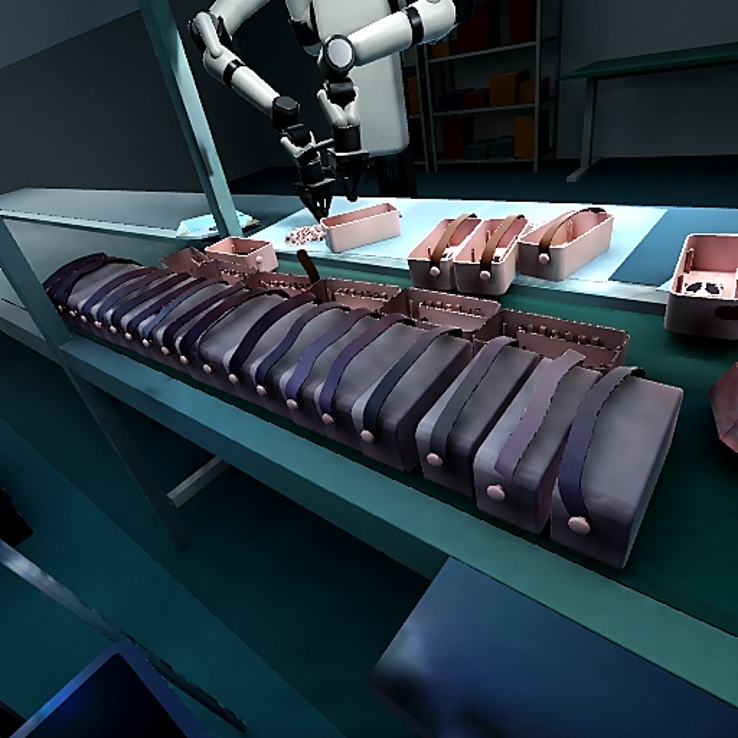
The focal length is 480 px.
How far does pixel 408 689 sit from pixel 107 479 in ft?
5.46

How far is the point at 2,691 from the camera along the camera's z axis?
1.14 metres

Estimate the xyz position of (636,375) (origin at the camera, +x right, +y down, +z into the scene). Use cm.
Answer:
(26.9, 0.7, 48.1)

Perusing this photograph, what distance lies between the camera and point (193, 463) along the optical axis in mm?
1705

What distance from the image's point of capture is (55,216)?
2.09 m

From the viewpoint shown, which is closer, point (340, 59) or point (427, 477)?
point (427, 477)

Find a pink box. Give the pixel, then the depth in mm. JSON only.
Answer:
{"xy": [353, 235], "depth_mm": 1056}

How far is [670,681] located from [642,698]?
0.085 feet

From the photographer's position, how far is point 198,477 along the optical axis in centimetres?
137.0

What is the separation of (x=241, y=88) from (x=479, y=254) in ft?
2.36

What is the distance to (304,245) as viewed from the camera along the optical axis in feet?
3.79

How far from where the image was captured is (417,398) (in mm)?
515

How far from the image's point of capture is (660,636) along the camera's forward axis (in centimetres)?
36.5

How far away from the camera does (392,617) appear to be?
1.12 meters

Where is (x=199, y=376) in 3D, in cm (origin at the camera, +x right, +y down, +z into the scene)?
(-26.9, 1.3, 76.1)

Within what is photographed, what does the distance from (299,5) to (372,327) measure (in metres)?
1.10

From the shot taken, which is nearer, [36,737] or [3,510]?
[36,737]

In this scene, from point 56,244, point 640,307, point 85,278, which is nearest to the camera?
point 640,307
